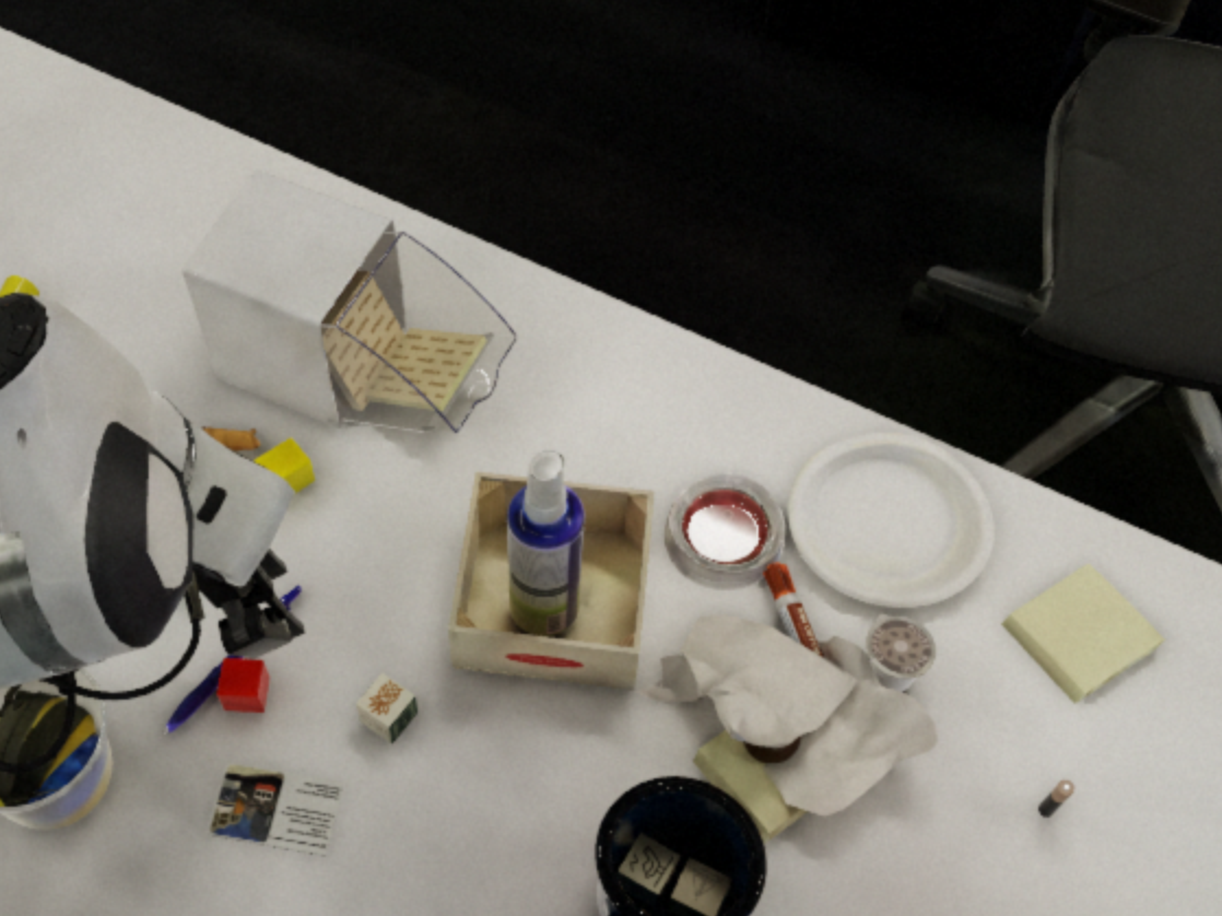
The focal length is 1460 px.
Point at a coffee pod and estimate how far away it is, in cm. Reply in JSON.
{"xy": [901, 659], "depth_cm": 100.5}
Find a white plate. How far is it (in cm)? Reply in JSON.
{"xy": [901, 510], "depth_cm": 111.1}
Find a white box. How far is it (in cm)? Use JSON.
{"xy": [252, 263], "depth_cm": 108.6}
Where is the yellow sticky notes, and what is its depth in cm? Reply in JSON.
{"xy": [1061, 635], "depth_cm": 104.4}
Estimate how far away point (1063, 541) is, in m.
1.095
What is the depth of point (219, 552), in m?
0.779
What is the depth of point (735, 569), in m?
1.088
